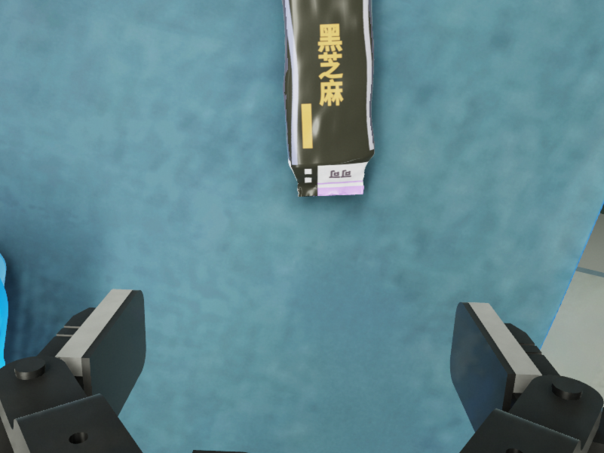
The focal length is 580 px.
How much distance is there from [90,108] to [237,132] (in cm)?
9.6

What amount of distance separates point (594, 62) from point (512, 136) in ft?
0.218

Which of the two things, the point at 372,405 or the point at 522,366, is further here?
the point at 372,405

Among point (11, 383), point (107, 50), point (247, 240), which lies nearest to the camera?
point (11, 383)

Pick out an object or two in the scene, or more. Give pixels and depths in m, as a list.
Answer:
- black wrapped snack [314,142]: 0.346 m

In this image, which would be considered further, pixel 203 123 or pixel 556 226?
pixel 556 226

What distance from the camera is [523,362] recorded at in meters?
0.115

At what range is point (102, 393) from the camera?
4.66 inches

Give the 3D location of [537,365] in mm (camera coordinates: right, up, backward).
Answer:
(49, -29, -122)

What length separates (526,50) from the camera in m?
0.369

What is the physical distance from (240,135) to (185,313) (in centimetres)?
13.7

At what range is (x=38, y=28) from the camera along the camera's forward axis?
360mm

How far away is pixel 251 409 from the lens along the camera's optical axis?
44.6cm

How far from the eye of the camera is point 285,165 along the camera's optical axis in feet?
1.276

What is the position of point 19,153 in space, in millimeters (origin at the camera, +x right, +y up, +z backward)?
(-187, 48, -384)

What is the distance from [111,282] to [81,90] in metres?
0.133

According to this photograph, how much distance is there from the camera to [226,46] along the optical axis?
365 millimetres

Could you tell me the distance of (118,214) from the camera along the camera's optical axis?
15.64 inches
